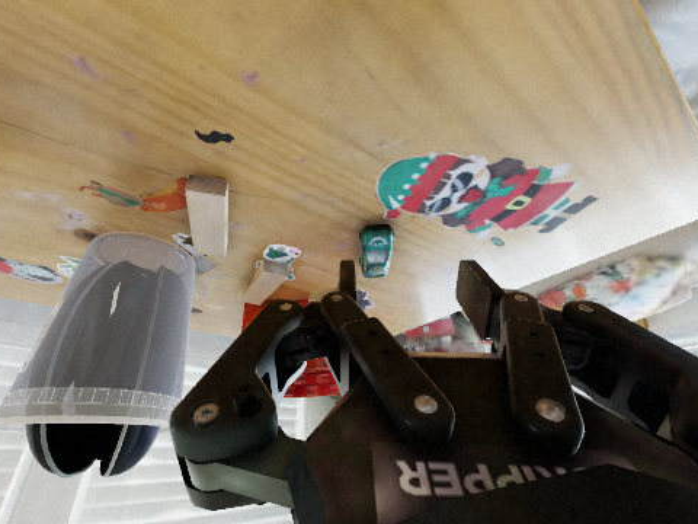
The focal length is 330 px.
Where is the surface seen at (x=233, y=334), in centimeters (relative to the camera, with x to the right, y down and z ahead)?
(-17.3, 10.6, 47.3)

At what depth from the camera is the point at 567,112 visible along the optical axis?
18.9cm

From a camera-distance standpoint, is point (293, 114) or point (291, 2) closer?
point (291, 2)

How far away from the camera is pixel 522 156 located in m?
0.214

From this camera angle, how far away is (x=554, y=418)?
0.068m

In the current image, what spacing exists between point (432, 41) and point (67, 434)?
36.0 cm

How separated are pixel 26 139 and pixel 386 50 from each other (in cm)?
20.4

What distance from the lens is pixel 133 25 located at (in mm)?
134

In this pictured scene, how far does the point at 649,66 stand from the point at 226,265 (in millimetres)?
314

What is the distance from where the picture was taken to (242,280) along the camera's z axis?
33.3cm

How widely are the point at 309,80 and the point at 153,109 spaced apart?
0.084 meters

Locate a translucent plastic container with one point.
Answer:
[124, 302]

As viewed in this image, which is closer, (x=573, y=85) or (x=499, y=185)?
(x=573, y=85)

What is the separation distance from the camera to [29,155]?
0.184 metres

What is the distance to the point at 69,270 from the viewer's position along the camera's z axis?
29.6 cm

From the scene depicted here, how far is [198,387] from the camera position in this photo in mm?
78

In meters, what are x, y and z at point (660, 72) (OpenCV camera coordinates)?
(0.154, -0.094, 0.172)

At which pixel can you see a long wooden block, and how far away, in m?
(208, 203), 0.210 m

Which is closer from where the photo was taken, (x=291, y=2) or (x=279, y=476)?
(x=279, y=476)
